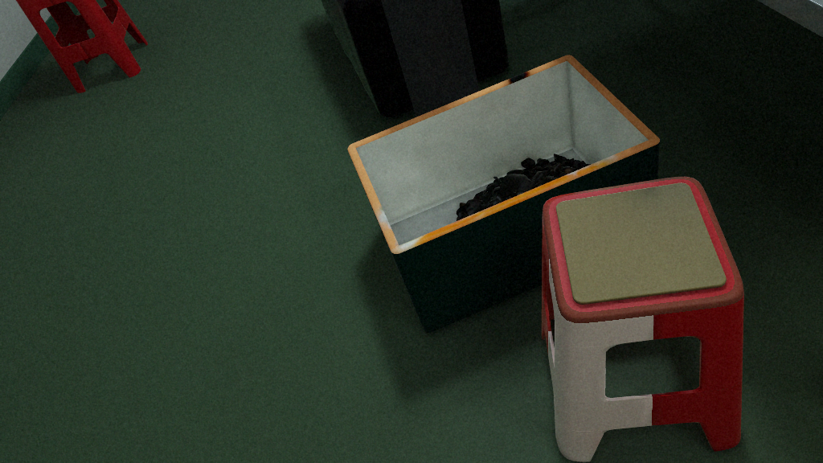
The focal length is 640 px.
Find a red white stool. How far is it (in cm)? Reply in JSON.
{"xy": [723, 355], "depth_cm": 104.9}
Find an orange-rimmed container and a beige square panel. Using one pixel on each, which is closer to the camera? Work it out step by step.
Orange-rimmed container: pixel (455, 249), depth ≈ 141.8 cm
Beige square panel: pixel (620, 231), depth ≈ 108.2 cm
Compare the depths: 108.2 < 141.8
Answer: beige square panel
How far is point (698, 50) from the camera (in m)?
2.072
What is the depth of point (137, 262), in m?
2.051
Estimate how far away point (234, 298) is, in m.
1.842
